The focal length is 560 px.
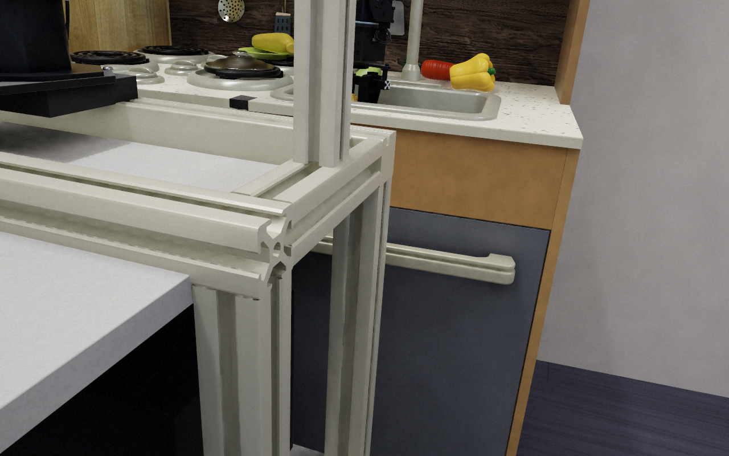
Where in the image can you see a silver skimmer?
(221, 13)

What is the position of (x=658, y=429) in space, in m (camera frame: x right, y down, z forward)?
(0.520, 0.356, 0.990)

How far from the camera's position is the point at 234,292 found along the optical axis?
0.931ft

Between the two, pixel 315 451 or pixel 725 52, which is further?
pixel 725 52

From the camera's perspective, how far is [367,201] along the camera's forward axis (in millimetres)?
468

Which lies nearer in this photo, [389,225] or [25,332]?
[25,332]

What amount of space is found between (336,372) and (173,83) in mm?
425

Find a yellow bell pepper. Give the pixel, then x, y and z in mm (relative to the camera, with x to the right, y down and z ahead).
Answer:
(462,74), at (136, -214, 778)

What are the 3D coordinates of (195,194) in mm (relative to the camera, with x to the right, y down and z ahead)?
(-92, -18, 304)

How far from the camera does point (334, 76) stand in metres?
0.34

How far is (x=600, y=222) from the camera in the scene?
103.0 centimetres

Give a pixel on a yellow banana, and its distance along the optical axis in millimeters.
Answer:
(277, 43), 888 millimeters

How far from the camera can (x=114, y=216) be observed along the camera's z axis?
0.959 feet

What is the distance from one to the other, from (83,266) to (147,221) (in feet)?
0.14

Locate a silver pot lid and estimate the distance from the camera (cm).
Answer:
(245, 61), 72.4 cm

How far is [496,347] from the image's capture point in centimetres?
66.5

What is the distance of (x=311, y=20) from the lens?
1.120 feet

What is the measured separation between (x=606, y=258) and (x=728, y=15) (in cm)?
44.2

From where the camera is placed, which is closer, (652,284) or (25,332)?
(25,332)

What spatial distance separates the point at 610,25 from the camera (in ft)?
2.99

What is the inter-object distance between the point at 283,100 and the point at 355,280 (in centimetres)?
25.1
